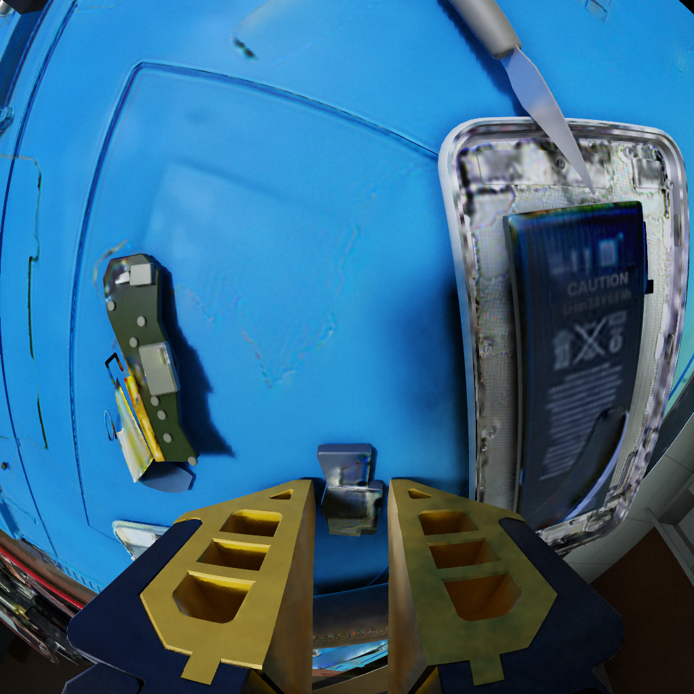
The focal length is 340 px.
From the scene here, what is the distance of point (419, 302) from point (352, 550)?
0.085 m

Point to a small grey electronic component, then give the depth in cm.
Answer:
(348, 474), 8.0 cm

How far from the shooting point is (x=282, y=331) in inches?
2.80

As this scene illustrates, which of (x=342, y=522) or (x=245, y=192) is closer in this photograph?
(x=245, y=192)

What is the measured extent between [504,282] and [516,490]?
0.191ft

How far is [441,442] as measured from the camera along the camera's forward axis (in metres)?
0.082

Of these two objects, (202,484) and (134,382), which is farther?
(202,484)

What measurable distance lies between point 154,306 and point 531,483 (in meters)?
0.103

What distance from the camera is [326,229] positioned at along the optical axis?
6.3cm

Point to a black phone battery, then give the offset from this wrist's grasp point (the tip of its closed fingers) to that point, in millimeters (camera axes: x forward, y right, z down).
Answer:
[585,263], offset (-32, 47, -56)

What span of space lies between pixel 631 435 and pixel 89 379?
6.44 inches

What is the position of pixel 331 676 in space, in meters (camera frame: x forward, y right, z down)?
(0.190, -0.013, 0.273)

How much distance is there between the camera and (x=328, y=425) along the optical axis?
80 millimetres

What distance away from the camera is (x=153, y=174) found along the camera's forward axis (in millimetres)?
58

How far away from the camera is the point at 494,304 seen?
65 mm

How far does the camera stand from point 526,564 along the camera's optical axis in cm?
4.1

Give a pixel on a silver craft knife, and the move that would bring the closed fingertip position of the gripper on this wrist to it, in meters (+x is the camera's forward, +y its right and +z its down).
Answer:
(497, 43), offset (-0.051, 0.024, -0.090)

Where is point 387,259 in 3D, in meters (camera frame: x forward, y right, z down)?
(0.065, 0.008, -0.017)

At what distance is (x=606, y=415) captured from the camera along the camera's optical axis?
0.070 m
